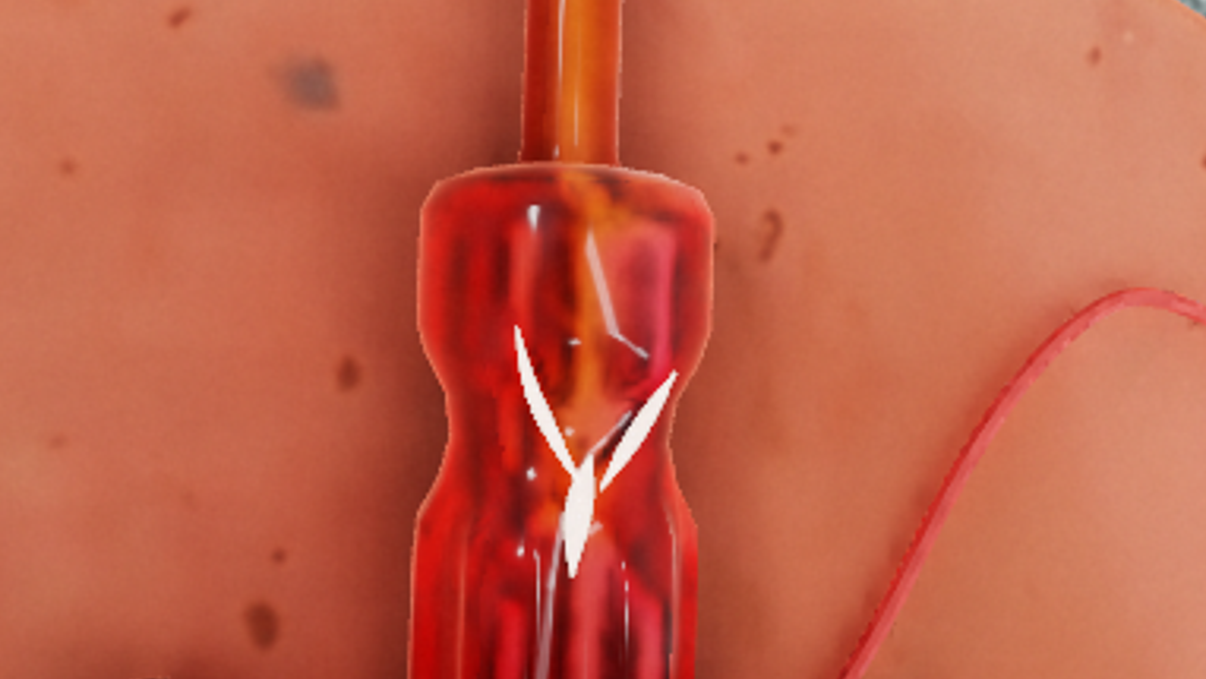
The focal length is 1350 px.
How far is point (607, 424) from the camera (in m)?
0.090
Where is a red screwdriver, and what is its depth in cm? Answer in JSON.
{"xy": [588, 648], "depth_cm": 8.9}
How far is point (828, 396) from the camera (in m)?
0.113
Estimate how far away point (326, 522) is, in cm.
10.5
